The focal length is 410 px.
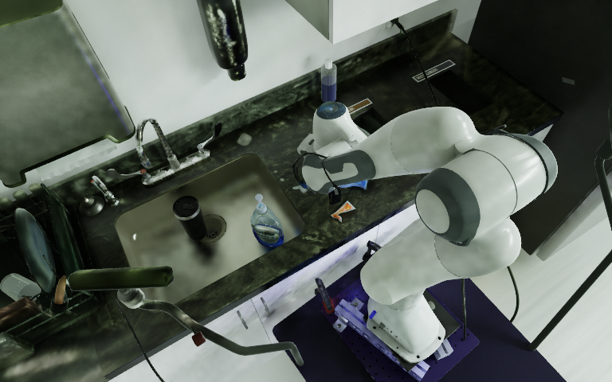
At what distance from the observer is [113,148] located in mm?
1124

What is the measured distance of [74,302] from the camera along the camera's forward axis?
117.3 centimetres

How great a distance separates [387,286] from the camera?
0.82 meters

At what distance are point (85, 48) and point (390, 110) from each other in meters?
1.04

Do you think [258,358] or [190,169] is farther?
[258,358]

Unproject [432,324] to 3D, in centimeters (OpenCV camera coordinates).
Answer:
(32.9, 34.7, 106.7)

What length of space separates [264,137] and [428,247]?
0.91m

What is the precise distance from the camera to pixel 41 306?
1.09 metres

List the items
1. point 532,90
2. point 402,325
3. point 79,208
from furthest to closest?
point 532,90 > point 79,208 > point 402,325

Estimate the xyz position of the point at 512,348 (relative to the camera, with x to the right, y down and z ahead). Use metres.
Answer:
(0.583, 0.446, 1.156)

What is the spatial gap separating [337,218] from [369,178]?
523 millimetres

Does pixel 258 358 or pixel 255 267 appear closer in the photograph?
pixel 255 267

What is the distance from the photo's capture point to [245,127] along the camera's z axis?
1537 mm

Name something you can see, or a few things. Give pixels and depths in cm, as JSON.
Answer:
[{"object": "faucet spout", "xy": [138, 133], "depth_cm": 114.3}, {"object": "bottle", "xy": [268, 228], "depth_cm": 128.8}, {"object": "dark round plate", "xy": [29, 239], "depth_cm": 99.4}]

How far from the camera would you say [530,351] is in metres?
1.15

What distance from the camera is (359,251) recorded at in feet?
4.65

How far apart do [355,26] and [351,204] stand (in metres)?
0.54

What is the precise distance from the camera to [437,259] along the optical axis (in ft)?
2.30
